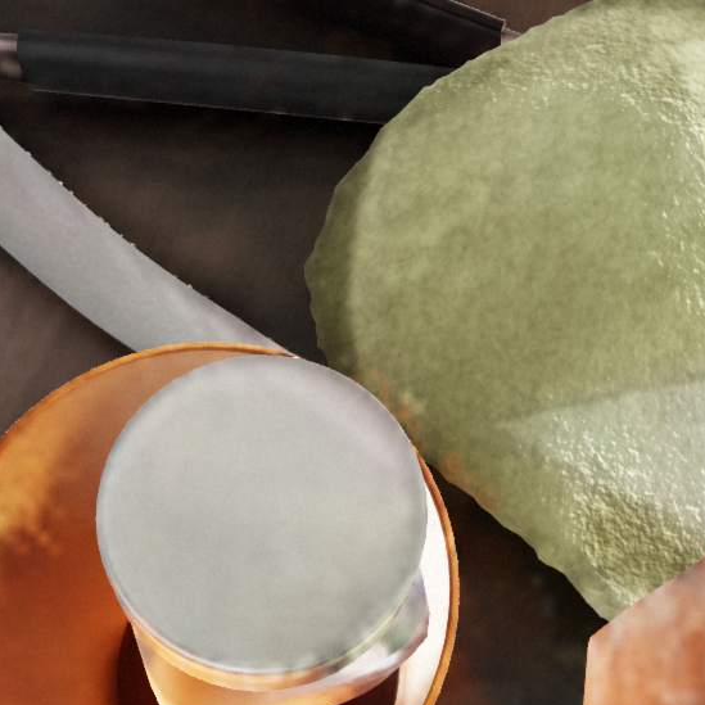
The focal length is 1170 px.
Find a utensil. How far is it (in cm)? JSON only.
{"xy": [68, 249], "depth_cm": 28.0}
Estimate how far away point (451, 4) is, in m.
0.286
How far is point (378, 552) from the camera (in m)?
0.145
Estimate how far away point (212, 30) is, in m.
0.311
